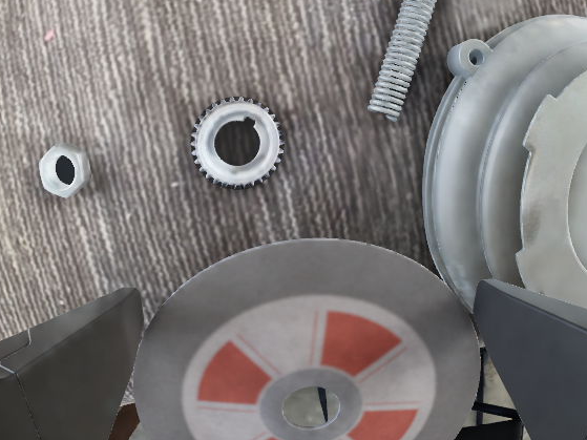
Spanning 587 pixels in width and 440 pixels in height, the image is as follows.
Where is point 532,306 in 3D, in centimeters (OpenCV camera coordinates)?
(5.1, 1.8, 8.4)

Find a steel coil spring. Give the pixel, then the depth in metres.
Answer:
(406,44), 0.148 metres

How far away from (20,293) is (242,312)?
0.126 metres

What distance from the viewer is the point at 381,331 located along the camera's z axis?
109 mm

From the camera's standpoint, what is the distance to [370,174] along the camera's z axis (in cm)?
16.5

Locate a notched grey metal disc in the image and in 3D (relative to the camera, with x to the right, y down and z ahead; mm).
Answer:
(561, 139), at (88, -26, 126)

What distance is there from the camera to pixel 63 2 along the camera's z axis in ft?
0.484

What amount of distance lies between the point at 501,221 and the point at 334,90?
78mm

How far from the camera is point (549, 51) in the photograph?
0.138m

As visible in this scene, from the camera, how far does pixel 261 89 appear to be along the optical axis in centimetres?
16.3

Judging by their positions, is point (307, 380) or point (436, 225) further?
point (436, 225)

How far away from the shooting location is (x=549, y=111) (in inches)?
4.91

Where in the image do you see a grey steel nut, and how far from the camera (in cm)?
(68, 177), 16.4 cm

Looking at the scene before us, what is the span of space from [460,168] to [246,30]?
3.70 inches

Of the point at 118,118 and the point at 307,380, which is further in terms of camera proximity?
the point at 118,118

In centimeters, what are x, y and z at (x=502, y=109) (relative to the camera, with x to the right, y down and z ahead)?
(7.4, -3.8, 14.2)

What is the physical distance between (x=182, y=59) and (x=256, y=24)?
0.031 metres

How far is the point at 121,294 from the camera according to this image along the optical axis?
0.096m

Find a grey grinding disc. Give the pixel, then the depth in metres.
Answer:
(270, 340), 0.108 metres

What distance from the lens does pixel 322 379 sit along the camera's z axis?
0.368 ft

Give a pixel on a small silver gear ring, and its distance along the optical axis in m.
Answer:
(242,160), 0.162 m

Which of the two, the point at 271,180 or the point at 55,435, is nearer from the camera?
the point at 55,435
